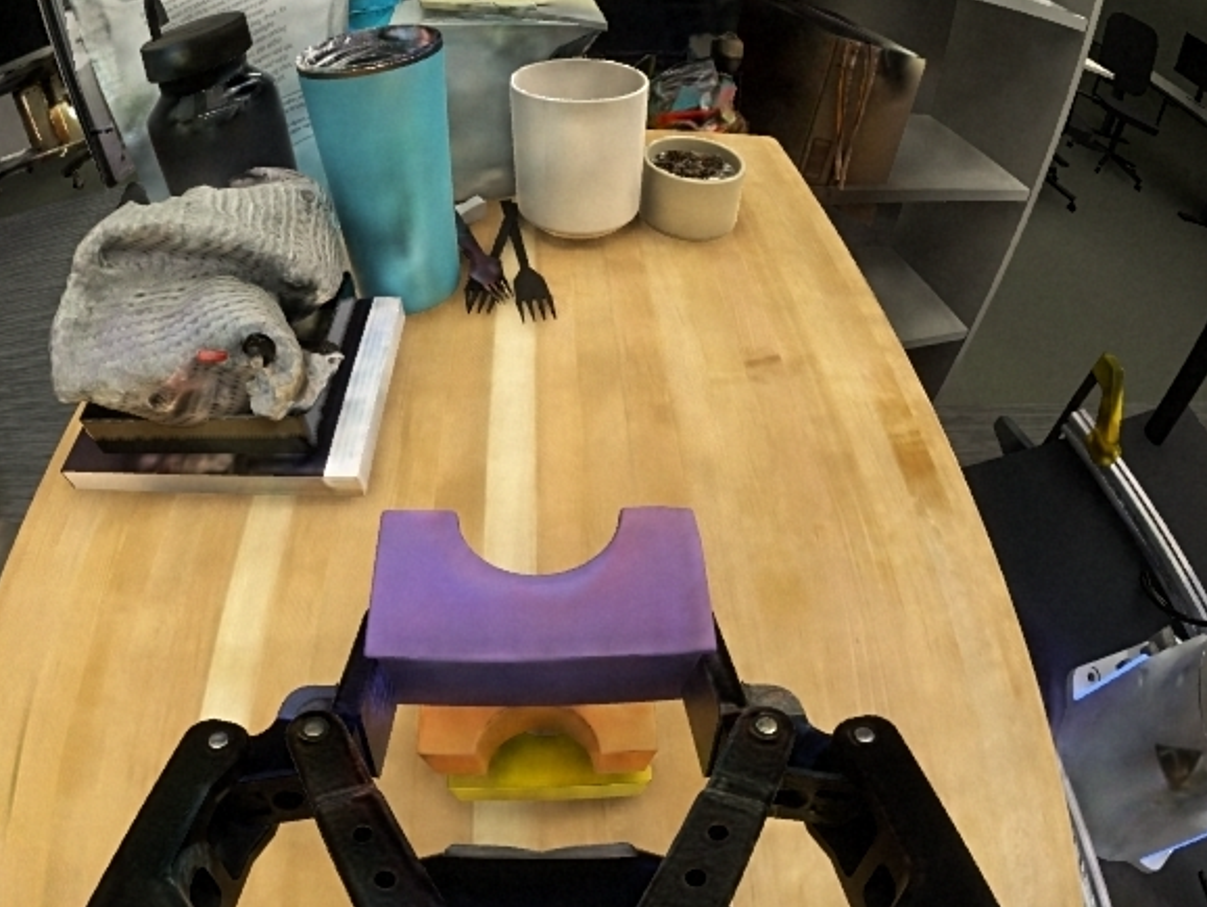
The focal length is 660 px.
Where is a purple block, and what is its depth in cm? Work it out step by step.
Location: (439, 621)
Edge pixels: (369, 609), (711, 604)
Size in pixels = √((711 − 369)² + (609 − 604)²) = 342 px
True size ≈ 7.6 cm
Depth = focal length × true size / size in pixels = 660 × 7.6 / 342 = 14.7 cm
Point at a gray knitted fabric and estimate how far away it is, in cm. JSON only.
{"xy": [222, 278], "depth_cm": 30.3}
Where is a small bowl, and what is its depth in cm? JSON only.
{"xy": [671, 199], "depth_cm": 46.4}
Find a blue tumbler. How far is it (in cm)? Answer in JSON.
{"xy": [379, 197], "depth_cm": 36.0}
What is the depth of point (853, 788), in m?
0.10
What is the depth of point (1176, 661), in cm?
26.3
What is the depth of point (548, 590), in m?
0.14
